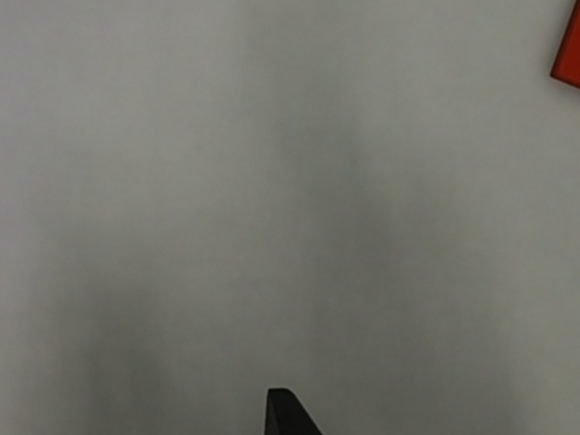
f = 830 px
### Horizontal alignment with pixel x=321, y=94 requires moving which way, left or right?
Right, I think.

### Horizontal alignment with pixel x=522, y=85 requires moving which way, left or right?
Right, I think.

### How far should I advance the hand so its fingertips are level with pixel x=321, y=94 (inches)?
Around 3.8in to go.

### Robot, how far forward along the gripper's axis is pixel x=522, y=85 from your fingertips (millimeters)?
Approx. 99mm.

